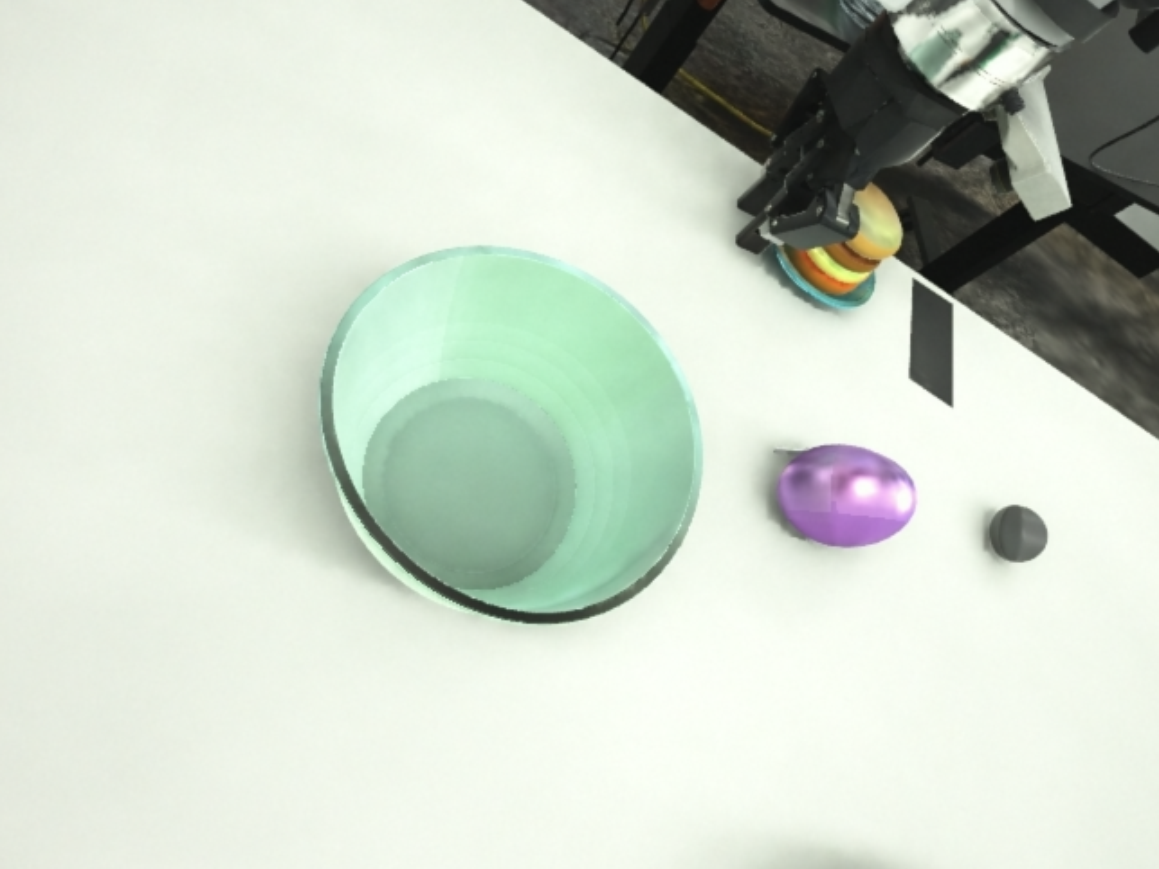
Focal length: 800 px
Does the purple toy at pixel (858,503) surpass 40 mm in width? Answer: yes
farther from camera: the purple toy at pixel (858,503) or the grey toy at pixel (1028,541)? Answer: the grey toy
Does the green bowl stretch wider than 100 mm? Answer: yes
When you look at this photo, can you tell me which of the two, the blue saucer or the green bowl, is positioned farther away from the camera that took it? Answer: the blue saucer
